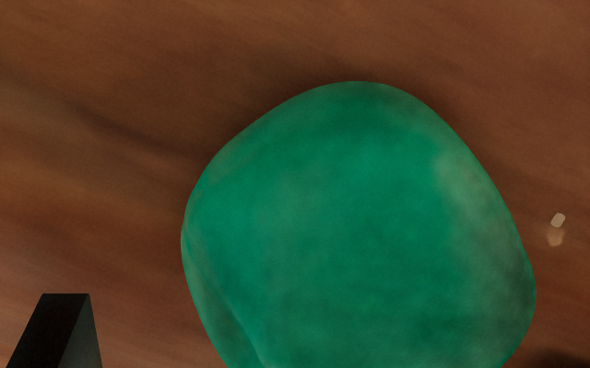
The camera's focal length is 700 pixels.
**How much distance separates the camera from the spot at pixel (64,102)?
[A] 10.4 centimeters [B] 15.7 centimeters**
B

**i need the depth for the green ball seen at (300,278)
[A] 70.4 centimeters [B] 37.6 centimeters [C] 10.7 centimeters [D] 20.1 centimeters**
C

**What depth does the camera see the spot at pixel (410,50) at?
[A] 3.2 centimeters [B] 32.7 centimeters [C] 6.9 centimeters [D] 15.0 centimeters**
D

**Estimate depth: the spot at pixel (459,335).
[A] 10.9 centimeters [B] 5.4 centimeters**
A

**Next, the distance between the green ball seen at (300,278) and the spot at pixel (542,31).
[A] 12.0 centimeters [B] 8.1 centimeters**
B

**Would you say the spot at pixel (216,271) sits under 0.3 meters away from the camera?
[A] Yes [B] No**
A

